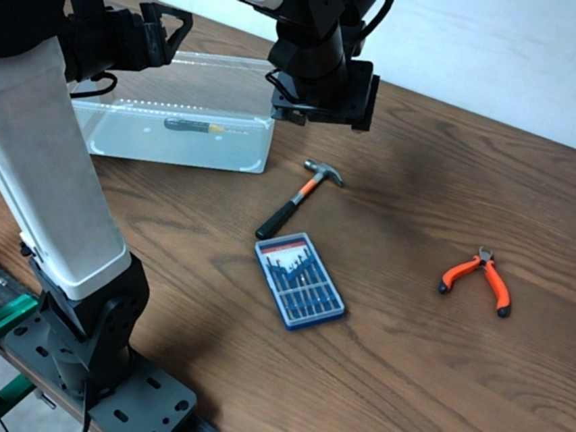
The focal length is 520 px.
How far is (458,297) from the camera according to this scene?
0.650m

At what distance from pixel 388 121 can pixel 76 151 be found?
692 millimetres

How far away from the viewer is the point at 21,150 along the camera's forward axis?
0.296 metres

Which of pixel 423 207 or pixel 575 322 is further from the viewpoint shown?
pixel 423 207

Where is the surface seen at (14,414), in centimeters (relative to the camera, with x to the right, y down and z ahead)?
(-66.0, 47.8, 124.6)

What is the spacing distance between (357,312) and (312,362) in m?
0.088

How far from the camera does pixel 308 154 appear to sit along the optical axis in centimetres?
84.5

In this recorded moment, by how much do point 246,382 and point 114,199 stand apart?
341mm

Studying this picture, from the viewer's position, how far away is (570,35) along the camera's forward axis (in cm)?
81.7

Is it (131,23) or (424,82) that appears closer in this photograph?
(131,23)

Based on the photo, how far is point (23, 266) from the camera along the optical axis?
2.094 feet

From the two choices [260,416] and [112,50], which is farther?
[112,50]

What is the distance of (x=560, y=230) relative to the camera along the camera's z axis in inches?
29.62

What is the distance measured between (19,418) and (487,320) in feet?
3.716

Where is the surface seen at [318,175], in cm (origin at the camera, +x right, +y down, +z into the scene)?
(4.6, -6.1, 78.7)

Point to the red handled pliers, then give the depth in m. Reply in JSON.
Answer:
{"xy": [488, 265], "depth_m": 0.674}

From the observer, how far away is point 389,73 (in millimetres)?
1024

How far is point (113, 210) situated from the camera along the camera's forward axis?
0.721 metres

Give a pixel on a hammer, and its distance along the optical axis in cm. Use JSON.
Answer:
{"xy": [273, 220], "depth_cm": 70.9}
